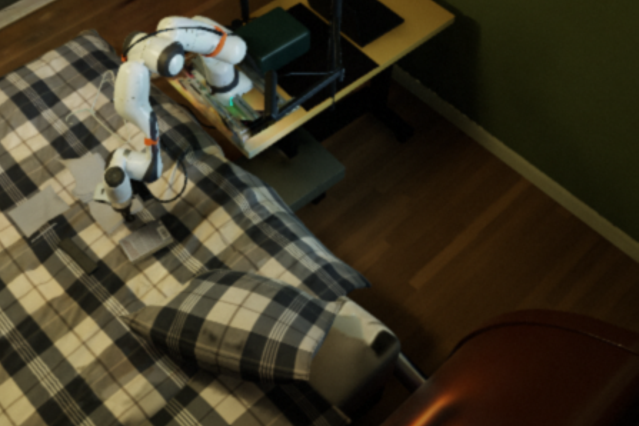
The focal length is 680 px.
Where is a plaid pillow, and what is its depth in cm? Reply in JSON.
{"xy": [265, 313], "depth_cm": 204.1}
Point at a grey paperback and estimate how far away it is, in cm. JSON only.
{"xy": [147, 240], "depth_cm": 247.7}
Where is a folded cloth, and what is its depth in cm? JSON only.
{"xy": [27, 218], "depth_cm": 257.3}
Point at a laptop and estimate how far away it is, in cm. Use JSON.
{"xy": [359, 12], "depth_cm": 294.0}
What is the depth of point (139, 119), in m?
2.19
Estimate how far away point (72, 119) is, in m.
2.86
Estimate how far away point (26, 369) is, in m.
2.19
